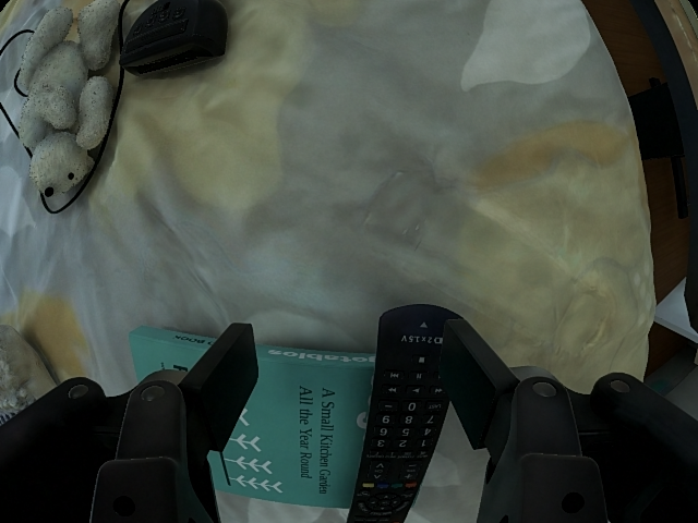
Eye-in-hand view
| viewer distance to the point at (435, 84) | 16.7 cm |
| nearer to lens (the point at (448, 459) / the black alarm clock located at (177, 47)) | the black alarm clock located at (177, 47) |
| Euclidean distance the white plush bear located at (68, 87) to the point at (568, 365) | 50.6 cm |
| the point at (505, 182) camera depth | 17.3 cm |
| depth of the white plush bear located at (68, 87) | 14.3 cm |
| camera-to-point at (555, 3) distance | 13.8 cm |
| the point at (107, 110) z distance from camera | 17.3 cm |
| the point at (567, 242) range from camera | 17.8 cm |
